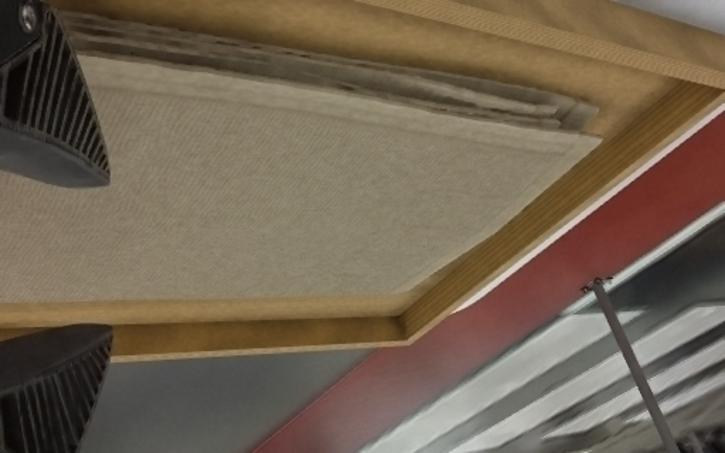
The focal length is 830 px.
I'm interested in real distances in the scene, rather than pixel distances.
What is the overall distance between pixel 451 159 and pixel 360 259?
0.286 feet

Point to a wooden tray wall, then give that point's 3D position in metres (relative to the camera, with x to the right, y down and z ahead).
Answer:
(603, 162), at (0.115, -0.031, 0.396)

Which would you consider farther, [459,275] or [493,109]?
[459,275]

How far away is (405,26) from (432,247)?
0.145m

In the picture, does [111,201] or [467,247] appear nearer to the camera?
[111,201]

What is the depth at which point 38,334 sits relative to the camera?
0.183m

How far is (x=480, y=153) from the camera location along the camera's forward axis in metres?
0.331

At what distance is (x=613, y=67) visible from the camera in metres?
0.338

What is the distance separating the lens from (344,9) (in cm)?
26.3

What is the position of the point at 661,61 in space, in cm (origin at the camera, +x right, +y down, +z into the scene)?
(11.3, -6.2, 31.2)

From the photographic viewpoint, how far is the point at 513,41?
0.996 feet

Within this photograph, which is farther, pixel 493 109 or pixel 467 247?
pixel 467 247

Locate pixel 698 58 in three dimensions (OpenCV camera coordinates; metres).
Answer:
(0.132, -0.066, 0.327)

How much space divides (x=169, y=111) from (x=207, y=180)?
1.68 inches

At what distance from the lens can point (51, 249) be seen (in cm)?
30.9

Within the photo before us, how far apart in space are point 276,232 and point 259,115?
81mm

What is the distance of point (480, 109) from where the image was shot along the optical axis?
31.3 centimetres

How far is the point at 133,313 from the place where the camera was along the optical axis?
1.347 ft
